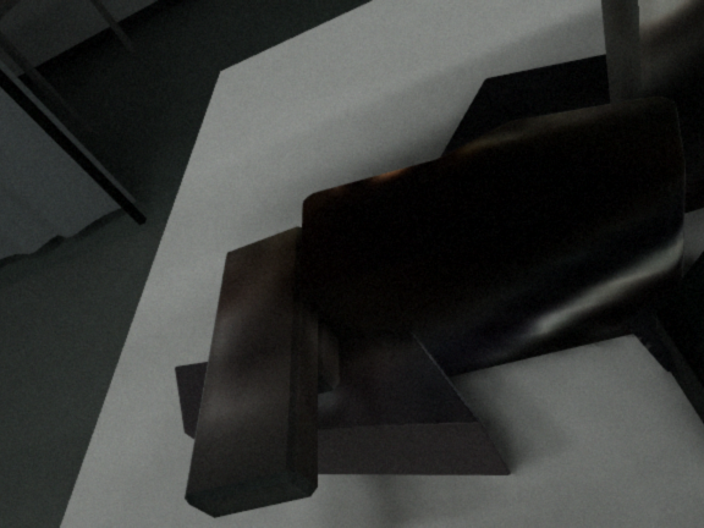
1. The spot at pixel (314, 166) and the dark glossy panel at (434, 240): which of them is farther from the lens?
spot at pixel (314, 166)
2. how far between the spot at pixel (474, 185) and the dark glossy panel at (434, 240)
(in centimetres)
3.6
3. Quick check: how far is the spot at pixel (326, 183) from the spot at pixel (577, 523) (centimetres)?
34.1
4. the camera and the spot at pixel (577, 523) less than 10 cm apart?
Nope.
5. Using depth, how far is the spot at pixel (116, 403) from the spot at pixel (645, 60) (centimetres)?
41.5
6. How far away from the viewer does the spot at pixel (116, 403) sit (centimetres)?
41.8
